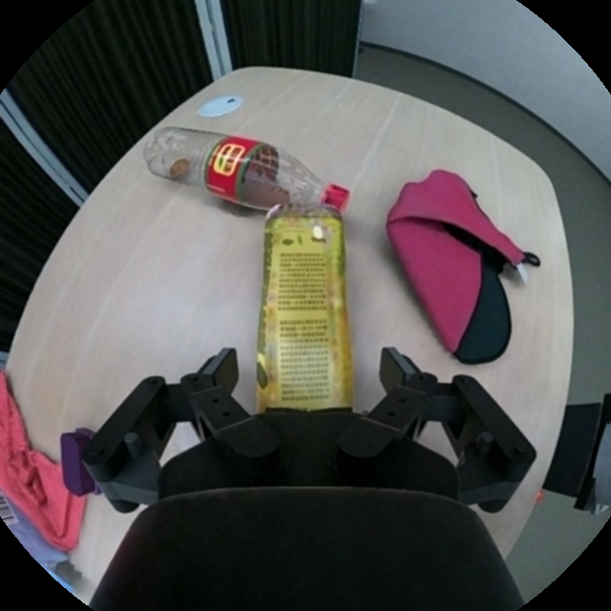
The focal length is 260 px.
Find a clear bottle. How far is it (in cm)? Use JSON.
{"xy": [264, 179], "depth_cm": 18.8}
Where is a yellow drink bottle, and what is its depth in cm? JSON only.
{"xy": [324, 372], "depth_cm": 13.7}
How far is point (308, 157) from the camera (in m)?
0.27
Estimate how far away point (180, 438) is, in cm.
17.5
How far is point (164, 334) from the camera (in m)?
0.20
